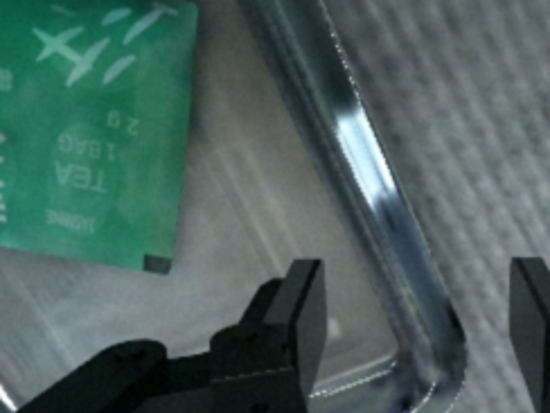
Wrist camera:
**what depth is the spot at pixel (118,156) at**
Close to 21.0 cm.

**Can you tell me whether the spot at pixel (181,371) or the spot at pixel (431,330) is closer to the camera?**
Pretty sure it's the spot at pixel (181,371).

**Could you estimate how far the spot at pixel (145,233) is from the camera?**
Somewhere near 22.1 cm.

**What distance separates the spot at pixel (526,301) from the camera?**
Around 13.0 cm.

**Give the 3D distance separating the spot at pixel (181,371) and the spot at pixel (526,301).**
Around 7.0 cm, point to point.

